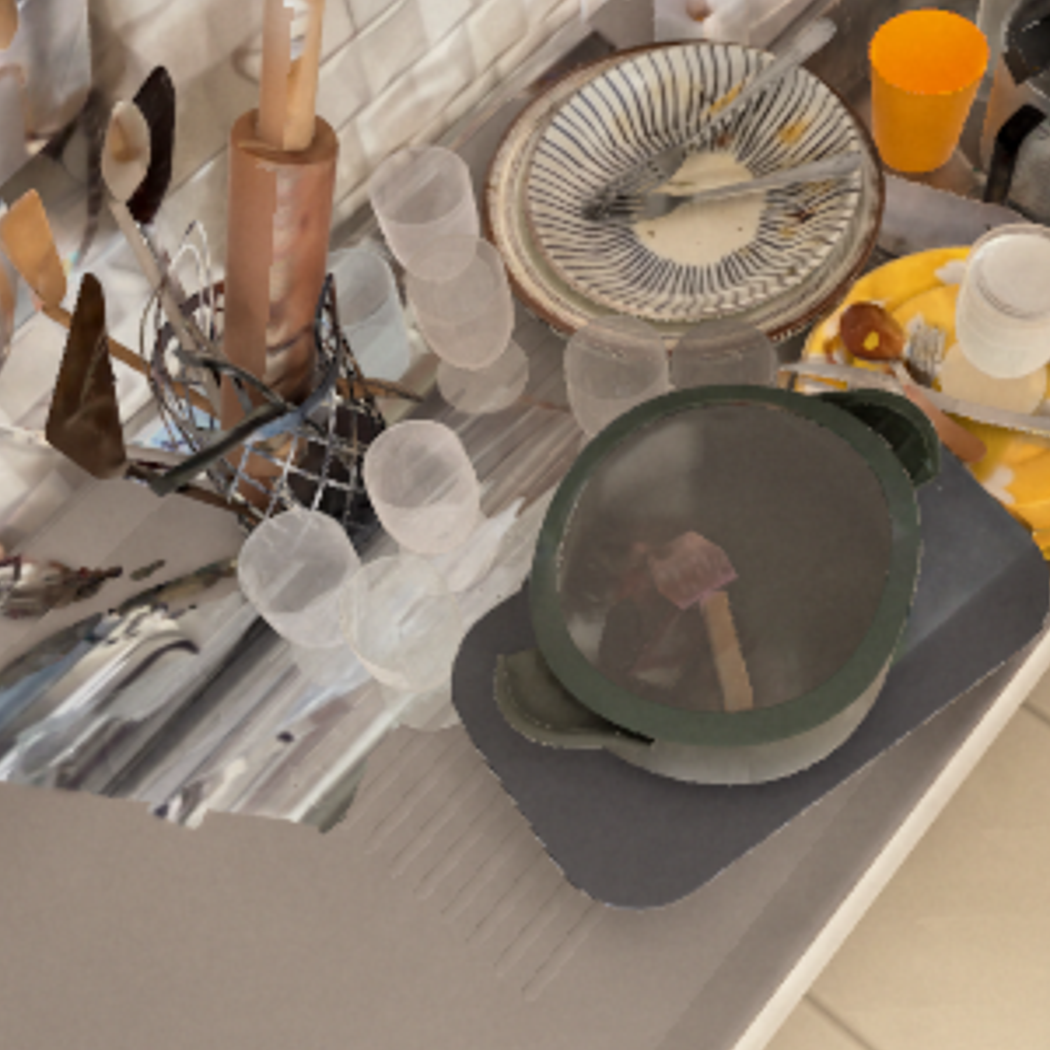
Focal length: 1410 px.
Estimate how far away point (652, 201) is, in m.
1.01
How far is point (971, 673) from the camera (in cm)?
77.8
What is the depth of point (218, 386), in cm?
89.0
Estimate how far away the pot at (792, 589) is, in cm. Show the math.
Physical size ≈ 19.7 cm
Edges: (532, 565), (919, 565)
Apparent size = 919 − 532 = 387 px
Distance from the camera = focal length × physical size / apparent size = 1410 × 19.7 / 387 = 71.8 cm
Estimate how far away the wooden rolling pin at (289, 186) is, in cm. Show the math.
Physical size ≈ 5.5 cm
Edges: (227, 185), (335, 188)
Apparent size = √((335 − 227)² + (188 − 185)²) = 108 px
Distance from the camera = focal length × physical size / apparent size = 1410 × 5.5 / 108 = 71.8 cm
